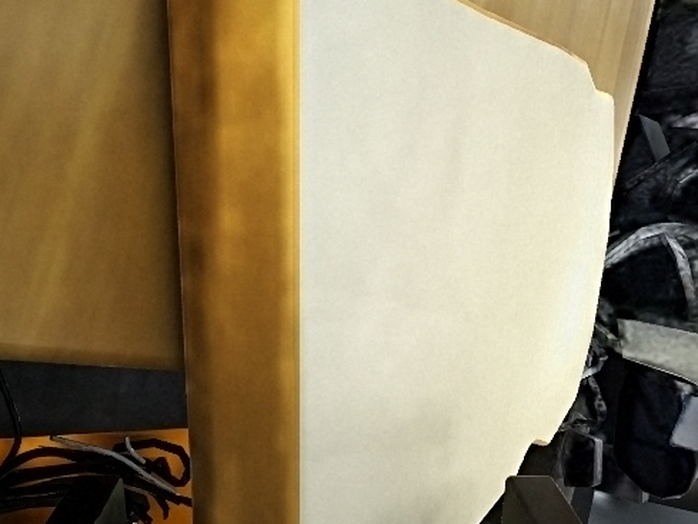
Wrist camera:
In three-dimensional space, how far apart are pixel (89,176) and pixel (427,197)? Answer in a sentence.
They're about 46 millimetres apart.

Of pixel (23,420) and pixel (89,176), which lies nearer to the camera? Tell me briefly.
Pixel (89,176), by the look of it.

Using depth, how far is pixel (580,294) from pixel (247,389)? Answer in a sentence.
It's about 115 millimetres.

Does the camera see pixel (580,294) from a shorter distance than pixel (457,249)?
no

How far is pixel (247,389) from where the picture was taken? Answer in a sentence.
I'd estimate 67 millimetres.

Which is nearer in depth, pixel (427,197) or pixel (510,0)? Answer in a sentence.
Pixel (427,197) is nearer.

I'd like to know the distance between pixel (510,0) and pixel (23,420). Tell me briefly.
Somewhere around 871 millimetres.

